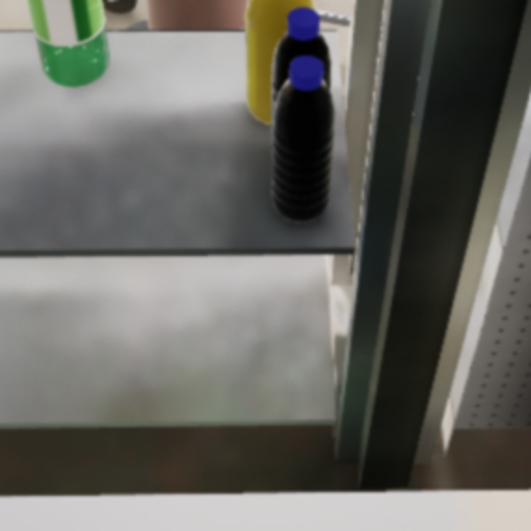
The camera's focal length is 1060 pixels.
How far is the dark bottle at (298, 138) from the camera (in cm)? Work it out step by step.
True size ~ 5.9 cm
Opposite edges: (273, 137), (333, 140)
Size in pixels = sqrt((333 - 273)**2 + (140 - 137)**2) = 60 px
Distance from the camera = focal length * true size / size in pixels = 1060 * 5.9 / 60 = 104.2 cm
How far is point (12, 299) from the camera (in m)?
1.495
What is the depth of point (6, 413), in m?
1.379
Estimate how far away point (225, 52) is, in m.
1.293
